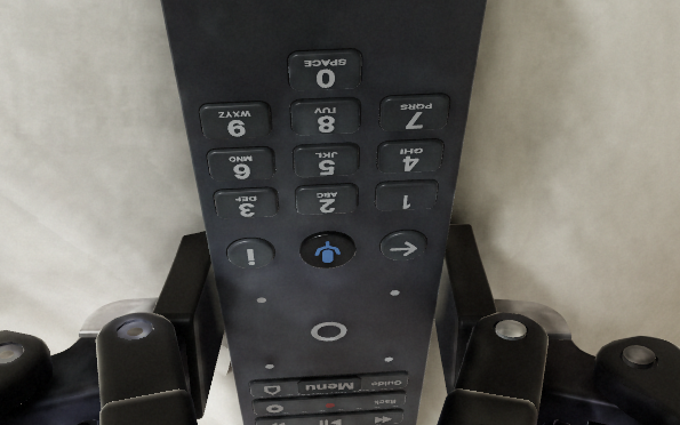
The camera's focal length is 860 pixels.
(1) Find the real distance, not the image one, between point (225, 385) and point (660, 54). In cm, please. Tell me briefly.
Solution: Going straight from point (225, 385) to point (660, 54) covers 12 centimetres.
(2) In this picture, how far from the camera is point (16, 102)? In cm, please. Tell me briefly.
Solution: Point (16, 102) is at a depth of 14 centimetres.
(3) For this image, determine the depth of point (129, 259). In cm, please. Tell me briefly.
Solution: From where the picture was taken, point (129, 259) is about 17 centimetres away.
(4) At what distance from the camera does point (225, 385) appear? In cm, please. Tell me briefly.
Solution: Seen from the camera, point (225, 385) lies at a depth of 21 centimetres.
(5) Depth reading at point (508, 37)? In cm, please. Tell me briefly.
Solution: From the lens, point (508, 37) is about 15 centimetres away.
